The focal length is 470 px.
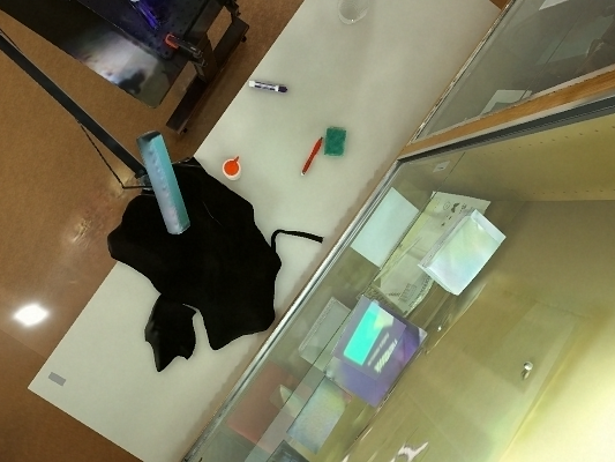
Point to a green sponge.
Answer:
[332, 142]

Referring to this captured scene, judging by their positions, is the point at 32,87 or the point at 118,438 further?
the point at 32,87

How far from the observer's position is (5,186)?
207.2cm

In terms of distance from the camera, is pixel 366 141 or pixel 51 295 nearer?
pixel 366 141

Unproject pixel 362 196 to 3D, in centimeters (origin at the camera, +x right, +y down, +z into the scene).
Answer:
(17.8, -11.0, 150.9)

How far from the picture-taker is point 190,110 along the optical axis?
204.7 cm

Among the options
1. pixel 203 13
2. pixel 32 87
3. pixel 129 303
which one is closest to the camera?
pixel 203 13

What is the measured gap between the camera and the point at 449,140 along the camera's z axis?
1.064 meters

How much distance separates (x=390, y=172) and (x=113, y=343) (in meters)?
1.007

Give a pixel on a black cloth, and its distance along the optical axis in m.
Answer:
(202, 255), 1.398 m

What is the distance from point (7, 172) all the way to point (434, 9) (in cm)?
191.2

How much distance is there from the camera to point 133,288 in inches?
56.47

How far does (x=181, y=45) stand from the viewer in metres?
1.304

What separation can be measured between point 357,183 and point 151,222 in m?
0.654

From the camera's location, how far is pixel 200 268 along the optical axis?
4.600 feet

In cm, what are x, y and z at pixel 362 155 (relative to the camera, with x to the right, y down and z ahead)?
(17.7, -24.2, 150.1)

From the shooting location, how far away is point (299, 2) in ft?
7.221

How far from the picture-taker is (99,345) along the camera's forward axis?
4.698 ft

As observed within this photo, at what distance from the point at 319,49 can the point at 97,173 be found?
124.5cm
